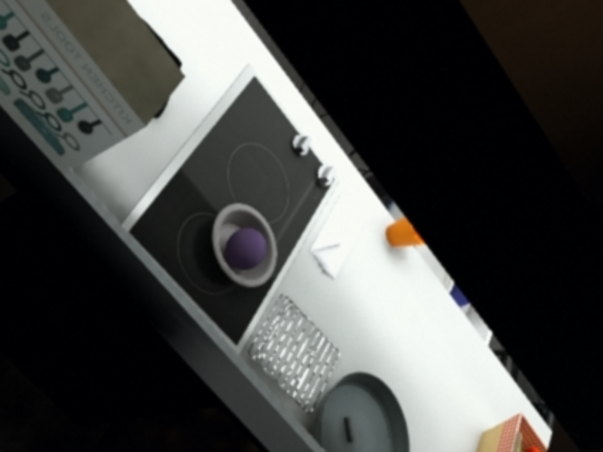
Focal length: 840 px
[request] Which is the closer of the two, the purple ball near (x=242, y=246) or pixel (x=546, y=337)?
[reply] pixel (x=546, y=337)
[request] Which is the closer of the two, the white paper sheet near (x=347, y=226) or pixel (x=6, y=165)?
[reply] pixel (x=6, y=165)
[request] Which is the closer of the two, pixel (x=252, y=280) or pixel (x=361, y=256)?
[reply] pixel (x=252, y=280)
[request] Estimate depth: pixel (x=212, y=131). (Unit: centimeters) A rough figure will do. Number only.
[reply] 153
